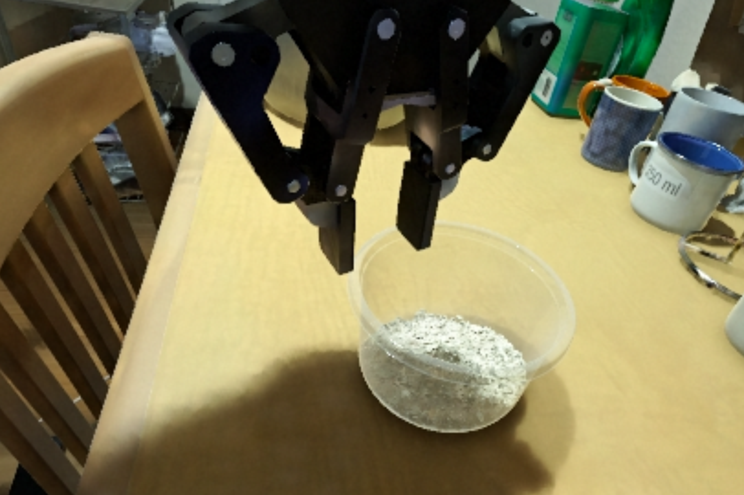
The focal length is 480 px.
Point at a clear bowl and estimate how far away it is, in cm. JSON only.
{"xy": [481, 270], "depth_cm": 35.5}
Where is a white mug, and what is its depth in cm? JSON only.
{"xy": [682, 175], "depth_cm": 52.5}
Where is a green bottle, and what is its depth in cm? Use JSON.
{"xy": [638, 43], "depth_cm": 72.6}
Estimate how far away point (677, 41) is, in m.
1.033
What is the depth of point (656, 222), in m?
0.562
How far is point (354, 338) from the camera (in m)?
0.344
